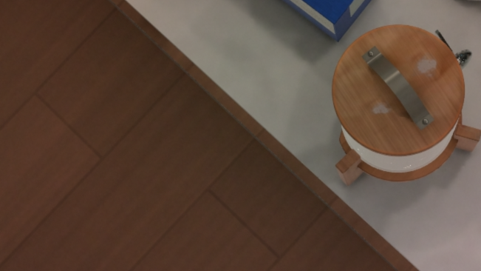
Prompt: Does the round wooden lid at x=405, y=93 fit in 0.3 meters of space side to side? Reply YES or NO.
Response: YES

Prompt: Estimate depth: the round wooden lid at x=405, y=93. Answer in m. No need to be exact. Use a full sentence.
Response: From the lens, the round wooden lid at x=405, y=93 is about 1.4 meters away.

